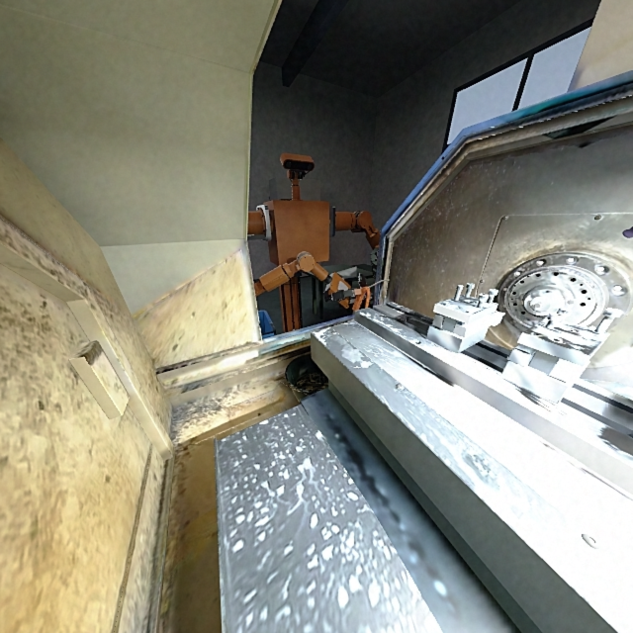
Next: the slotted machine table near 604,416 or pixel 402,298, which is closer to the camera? The slotted machine table near 604,416.
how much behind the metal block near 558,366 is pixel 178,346 0.324 m.
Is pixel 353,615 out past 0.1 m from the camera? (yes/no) Yes.
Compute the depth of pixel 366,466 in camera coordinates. 0.336 m.
